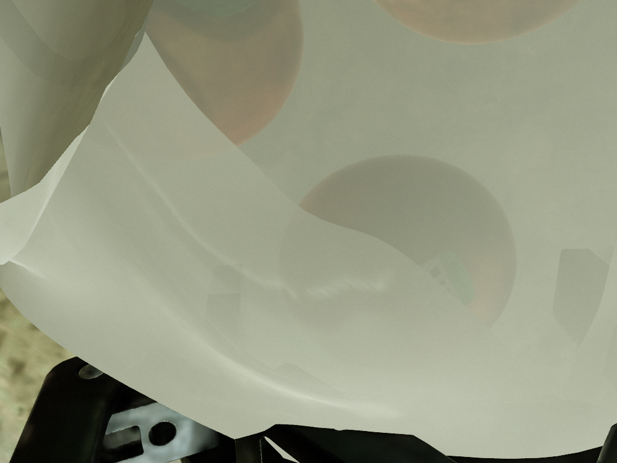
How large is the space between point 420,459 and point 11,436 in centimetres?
20.0

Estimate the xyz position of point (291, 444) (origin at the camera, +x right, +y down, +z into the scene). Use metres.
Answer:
(-0.002, 0.031, 0.084)

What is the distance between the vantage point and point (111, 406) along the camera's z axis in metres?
0.100

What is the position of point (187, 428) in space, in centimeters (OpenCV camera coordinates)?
(-2.3, 3.8, 11.1)

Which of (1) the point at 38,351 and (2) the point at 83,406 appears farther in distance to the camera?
(1) the point at 38,351

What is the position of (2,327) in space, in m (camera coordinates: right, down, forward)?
(-0.108, 0.034, 0.205)

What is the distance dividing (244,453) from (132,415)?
0.079 feet

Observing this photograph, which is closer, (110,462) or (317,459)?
(317,459)

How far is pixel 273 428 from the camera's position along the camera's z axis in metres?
0.087

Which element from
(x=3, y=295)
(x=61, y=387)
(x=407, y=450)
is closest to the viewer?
(x=407, y=450)

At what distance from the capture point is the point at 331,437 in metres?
0.081

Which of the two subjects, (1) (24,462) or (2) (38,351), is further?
(2) (38,351)

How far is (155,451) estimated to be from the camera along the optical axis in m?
0.111

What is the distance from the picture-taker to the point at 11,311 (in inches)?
7.99

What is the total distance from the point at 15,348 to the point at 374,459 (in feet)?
0.572

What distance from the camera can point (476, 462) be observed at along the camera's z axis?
3.35 inches

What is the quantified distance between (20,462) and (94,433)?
0.011 metres

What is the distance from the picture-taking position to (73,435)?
90mm

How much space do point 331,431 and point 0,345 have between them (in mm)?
170

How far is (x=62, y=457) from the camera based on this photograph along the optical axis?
8.6 cm

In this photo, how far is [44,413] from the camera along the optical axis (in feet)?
0.311

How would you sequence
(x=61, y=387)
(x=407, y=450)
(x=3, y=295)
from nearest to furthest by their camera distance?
(x=407, y=450)
(x=61, y=387)
(x=3, y=295)

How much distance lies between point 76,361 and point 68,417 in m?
0.016
